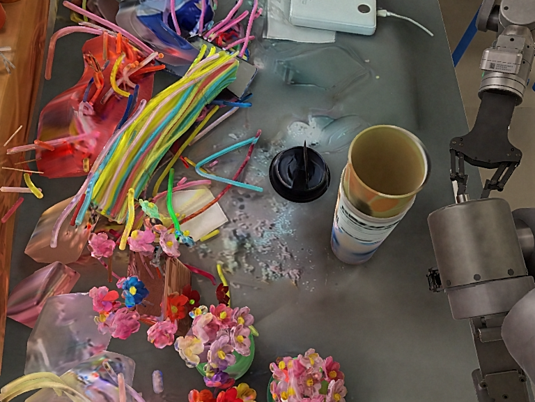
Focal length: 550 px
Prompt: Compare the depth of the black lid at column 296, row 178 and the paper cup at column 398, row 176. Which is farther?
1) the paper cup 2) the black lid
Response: 2

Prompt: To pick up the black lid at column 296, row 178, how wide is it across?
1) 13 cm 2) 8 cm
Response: 2

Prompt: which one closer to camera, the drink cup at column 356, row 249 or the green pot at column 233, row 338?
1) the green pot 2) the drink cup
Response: 1

